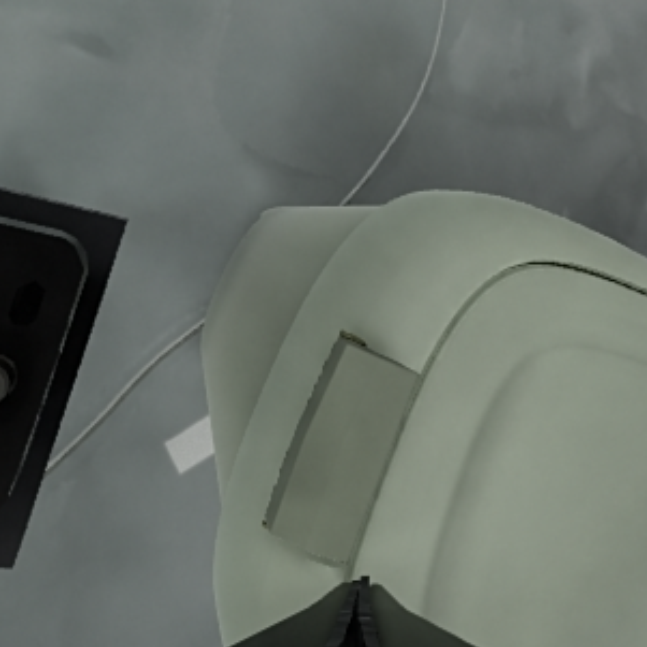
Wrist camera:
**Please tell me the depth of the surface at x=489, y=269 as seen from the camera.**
around 18.8 cm

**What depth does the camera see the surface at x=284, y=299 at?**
around 28.9 cm

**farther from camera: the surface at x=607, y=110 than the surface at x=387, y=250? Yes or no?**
yes

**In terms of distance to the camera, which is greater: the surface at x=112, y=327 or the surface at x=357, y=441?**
the surface at x=112, y=327

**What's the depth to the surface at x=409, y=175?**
around 60.1 cm

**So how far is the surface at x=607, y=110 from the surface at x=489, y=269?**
around 65.6 cm

